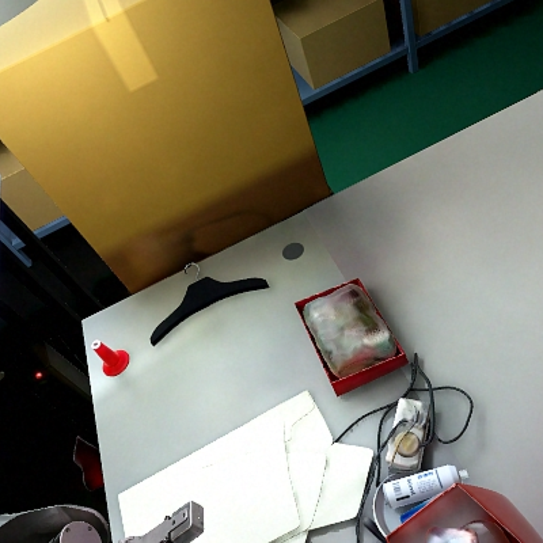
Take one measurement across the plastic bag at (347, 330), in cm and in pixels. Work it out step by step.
Physical size ≈ 13.1 cm
Endpoints: (317, 346), (378, 316)
Size in pixels = √((378 − 317)² + (346 − 316)²) = 68 px
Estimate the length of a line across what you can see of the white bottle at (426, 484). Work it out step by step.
Physical size ≈ 13.4 cm
Endpoints: (385, 497), (468, 472)
Size in pixels = √((468 − 385)² + (497 − 472)²) = 87 px
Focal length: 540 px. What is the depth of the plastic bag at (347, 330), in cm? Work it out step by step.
Distance = focal length × physical size ÷ size in pixels = 540 × 13.1 ÷ 68 = 104.0 cm
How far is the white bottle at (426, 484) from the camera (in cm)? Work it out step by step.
Distance = focal length × physical size ÷ size in pixels = 540 × 13.4 ÷ 87 = 83.2 cm
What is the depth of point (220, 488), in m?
0.975
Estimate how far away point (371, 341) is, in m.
1.008
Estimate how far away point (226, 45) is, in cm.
105.6
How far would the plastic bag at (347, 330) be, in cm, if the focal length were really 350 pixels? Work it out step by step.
Distance = focal length × physical size ÷ size in pixels = 350 × 13.1 ÷ 68 = 67.4 cm
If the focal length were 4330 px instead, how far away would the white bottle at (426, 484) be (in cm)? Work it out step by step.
Distance = focal length × physical size ÷ size in pixels = 4330 × 13.4 ÷ 87 = 666.9 cm
